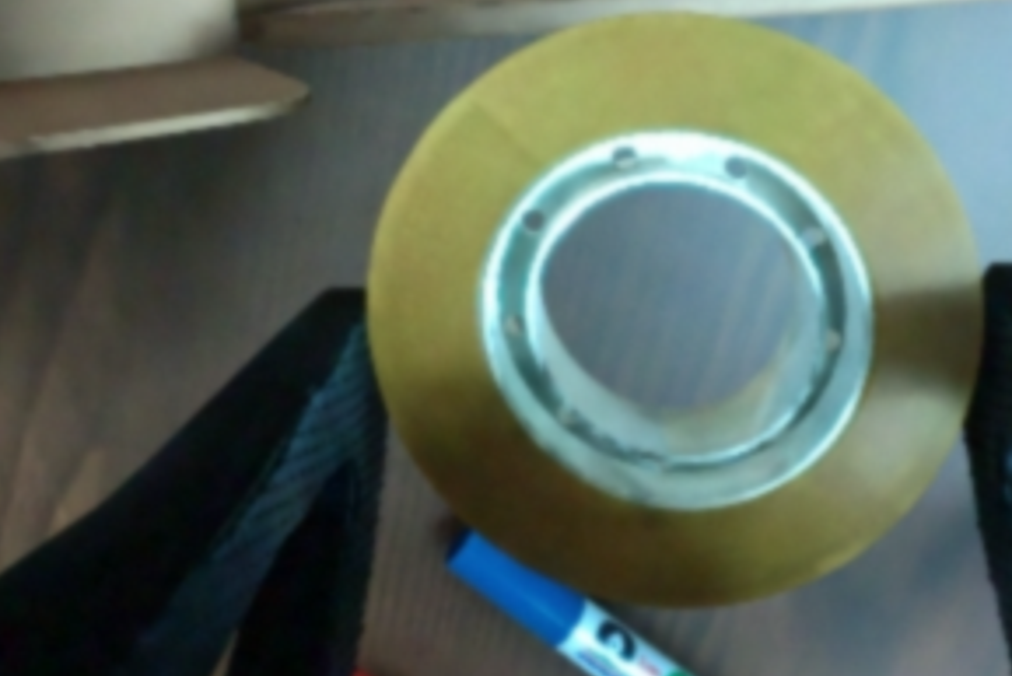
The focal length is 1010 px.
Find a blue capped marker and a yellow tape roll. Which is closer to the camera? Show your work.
Blue capped marker: at (597, 635), depth ≈ 27.1 cm
Yellow tape roll: at (772, 513), depth ≈ 9.3 cm
Depths: 9.3 < 27.1
Answer: yellow tape roll
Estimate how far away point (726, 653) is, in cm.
28.7
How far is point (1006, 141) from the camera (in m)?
0.252
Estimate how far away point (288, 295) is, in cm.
26.5
